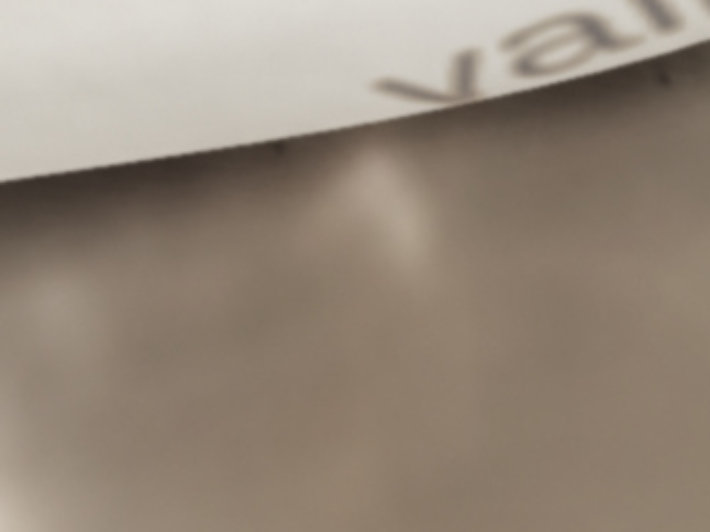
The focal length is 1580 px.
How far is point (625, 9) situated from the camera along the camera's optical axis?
0.154 metres

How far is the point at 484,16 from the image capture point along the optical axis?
150 millimetres

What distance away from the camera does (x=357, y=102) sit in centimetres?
15.8

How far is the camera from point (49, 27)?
14.3 centimetres

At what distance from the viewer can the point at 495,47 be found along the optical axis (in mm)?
154

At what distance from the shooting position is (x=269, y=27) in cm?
14.5

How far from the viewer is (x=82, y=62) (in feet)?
0.477

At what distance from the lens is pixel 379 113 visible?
0.162 metres

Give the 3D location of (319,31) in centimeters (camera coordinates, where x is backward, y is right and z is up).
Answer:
(-14.6, -0.3, 2.2)

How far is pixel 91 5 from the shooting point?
0.143m
